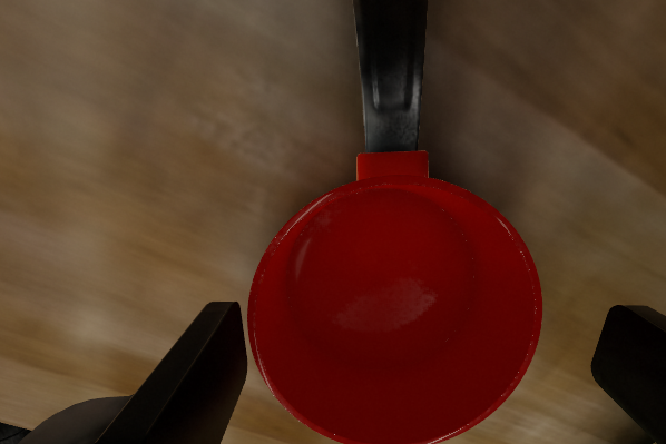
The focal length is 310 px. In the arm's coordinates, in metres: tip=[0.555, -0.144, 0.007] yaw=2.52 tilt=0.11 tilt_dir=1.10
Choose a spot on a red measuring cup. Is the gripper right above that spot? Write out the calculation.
Red measuring cup: pixel (452, 319)
Spot straight below the gripper: (398, 270)
Offset right in the picture ≈ 0.019 m
Offset up in the picture ≈ -0.018 m
Picture right, in the arm's axes = (cos(yaw), sin(yaw)) = (cos(2.52), sin(2.52)) = (-0.813, 0.582)
Picture up, in the arm's axes = (-sin(yaw), cos(yaw)) = (-0.582, -0.813)
Move = offset right × picture right + offset up × picture up = 0.019 × (-0.813, 0.582) + (-0.018) × (-0.582, -0.813) = (-0.005, 0.026) m
Goal = tip + move = (0.555, -0.144) + (-0.005, 0.026) = (0.550, -0.118) m
Distance to move = √((-0.005)² + 0.026²) = 0.026 m
Lined up (within 0.02 m)? 0.026 ≥ 0.02, so no
